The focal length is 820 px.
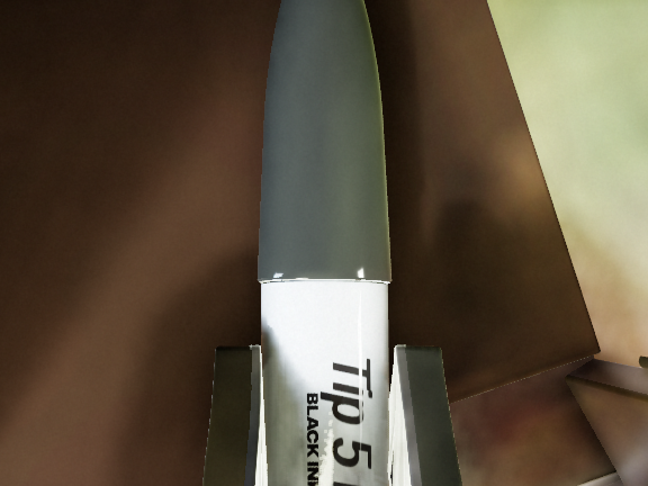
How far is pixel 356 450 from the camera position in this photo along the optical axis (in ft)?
0.42

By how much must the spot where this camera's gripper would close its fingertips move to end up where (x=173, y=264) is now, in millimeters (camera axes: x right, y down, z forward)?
(-30, -19, 27)

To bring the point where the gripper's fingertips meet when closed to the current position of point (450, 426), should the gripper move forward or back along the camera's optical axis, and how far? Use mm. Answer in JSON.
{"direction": "back", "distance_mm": 18}

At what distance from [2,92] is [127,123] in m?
0.03

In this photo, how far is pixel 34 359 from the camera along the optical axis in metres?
0.15

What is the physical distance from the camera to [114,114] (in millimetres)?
160

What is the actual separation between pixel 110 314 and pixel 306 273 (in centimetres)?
4.9

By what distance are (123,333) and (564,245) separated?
0.09 meters

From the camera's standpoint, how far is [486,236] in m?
0.17

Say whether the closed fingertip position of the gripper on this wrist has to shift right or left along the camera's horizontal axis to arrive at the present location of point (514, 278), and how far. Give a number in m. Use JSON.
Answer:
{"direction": "right", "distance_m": 0.038}

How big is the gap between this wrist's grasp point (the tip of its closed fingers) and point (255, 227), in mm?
41

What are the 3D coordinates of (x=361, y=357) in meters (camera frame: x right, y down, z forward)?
(0.006, 0.018, 0.129)

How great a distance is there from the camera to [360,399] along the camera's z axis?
0.13 metres

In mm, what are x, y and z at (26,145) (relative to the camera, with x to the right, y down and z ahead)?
(-57, -19, 157)

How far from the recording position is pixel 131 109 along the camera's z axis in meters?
0.16

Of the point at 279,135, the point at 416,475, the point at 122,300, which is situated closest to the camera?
the point at 416,475

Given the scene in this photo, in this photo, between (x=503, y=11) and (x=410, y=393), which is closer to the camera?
(x=410, y=393)

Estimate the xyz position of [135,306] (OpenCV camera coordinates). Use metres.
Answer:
(-0.036, 0.012, 0.158)

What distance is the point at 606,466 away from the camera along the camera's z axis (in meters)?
0.17

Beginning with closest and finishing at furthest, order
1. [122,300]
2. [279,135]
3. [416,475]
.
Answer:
[416,475] → [279,135] → [122,300]

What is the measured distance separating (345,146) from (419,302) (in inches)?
1.79

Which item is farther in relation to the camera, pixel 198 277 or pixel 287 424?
pixel 198 277

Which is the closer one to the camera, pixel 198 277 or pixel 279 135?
pixel 279 135

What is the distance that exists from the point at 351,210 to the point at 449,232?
0.04 m

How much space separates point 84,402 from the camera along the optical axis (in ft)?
0.51

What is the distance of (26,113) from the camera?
0.16m

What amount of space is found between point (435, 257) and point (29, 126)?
0.275 ft
